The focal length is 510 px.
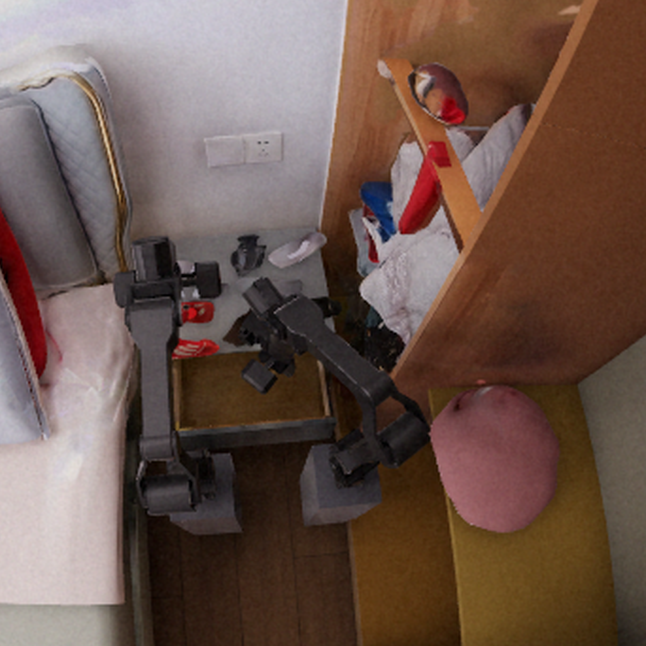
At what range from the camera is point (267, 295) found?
84.7 cm

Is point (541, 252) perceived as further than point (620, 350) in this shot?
No

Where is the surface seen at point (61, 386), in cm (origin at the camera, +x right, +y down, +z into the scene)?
(-53.3, 11.8, 93.4)

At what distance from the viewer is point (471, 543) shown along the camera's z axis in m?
0.946

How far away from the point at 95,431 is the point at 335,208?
2.574ft

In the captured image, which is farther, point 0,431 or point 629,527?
point 629,527

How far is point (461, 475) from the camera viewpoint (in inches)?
37.36

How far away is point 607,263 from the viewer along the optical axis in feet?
2.193

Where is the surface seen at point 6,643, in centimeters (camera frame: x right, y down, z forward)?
(-62.2, 62.7, 72.0)

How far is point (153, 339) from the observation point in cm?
65.8

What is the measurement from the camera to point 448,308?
2.544ft

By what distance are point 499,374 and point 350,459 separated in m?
0.390

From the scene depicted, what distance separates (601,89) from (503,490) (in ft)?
2.519

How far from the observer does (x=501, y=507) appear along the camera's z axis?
92.6 cm

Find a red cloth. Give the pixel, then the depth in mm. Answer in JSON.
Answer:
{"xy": [429, 203], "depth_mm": 765}

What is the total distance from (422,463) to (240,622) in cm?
69.7

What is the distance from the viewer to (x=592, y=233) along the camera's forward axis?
0.604 metres

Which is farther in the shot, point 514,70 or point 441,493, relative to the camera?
point 441,493
